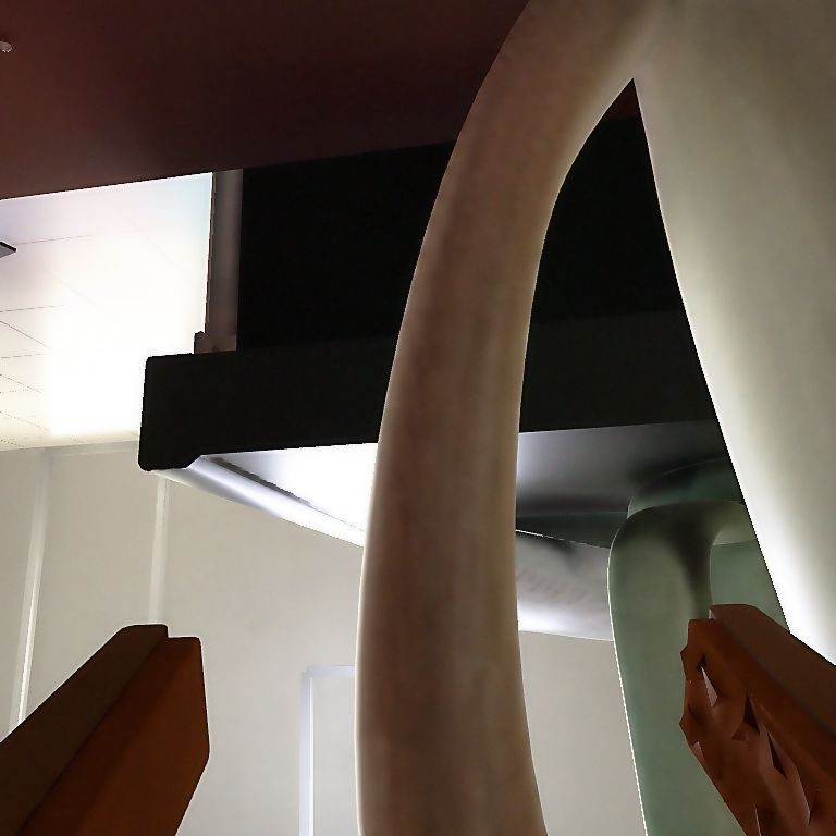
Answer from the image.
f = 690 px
(1) In which lateral direction, left or right, does the point at (315, 247) sit relative to the gripper?
Solution: left
(2) side-to-side offset of the point at (561, 609) from fingertips
No need to be exact.
Solution: right 3 in
(3) how much further forward from fingertips to the point at (561, 609)
No need to be exact.
Solution: 12 in
(4) For the gripper to line up with the point at (315, 247), what vertical move in the end effector's frame is needed? No need to be exact.
Solution: up 2 in
